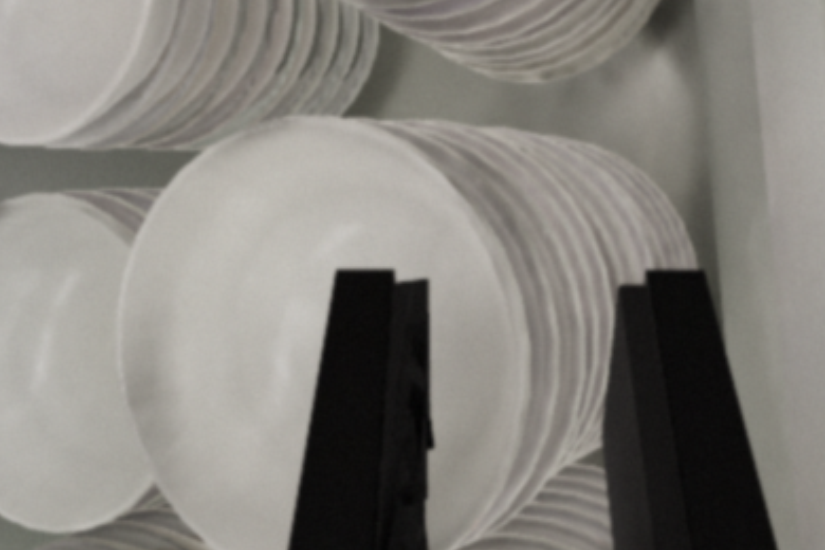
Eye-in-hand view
<question>Work out how far left or right the point at (335,79) is from the claw.</question>
<answer>4.2cm left.</answer>
<question>What forward advance puts the fingertips level with the point at (335,79)?</question>
<answer>16.6cm.</answer>
